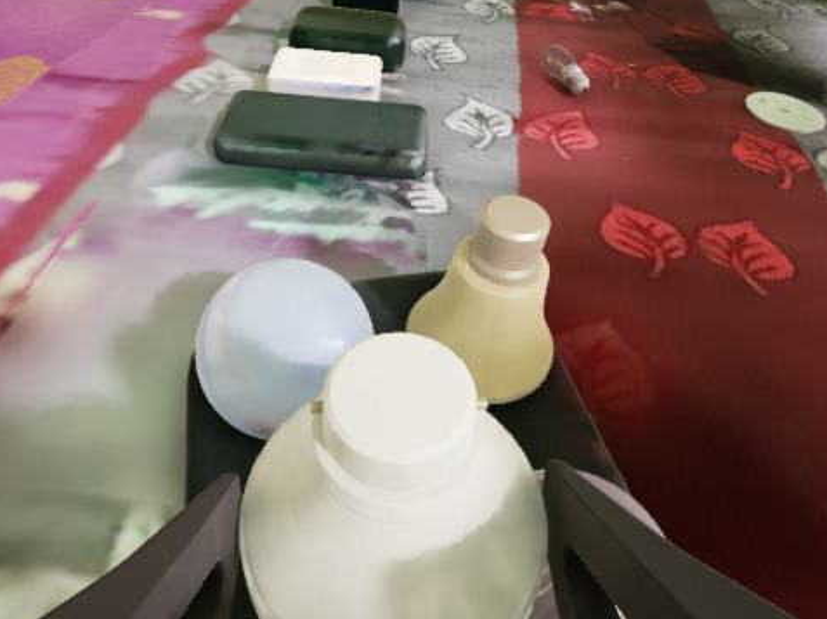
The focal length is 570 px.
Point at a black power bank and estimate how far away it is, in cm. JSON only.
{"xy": [392, 146], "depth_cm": 33.5}
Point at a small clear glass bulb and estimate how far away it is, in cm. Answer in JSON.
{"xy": [569, 78], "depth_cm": 42.8}
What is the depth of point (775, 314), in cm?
28.5
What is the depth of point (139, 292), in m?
0.264
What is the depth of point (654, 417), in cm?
23.7
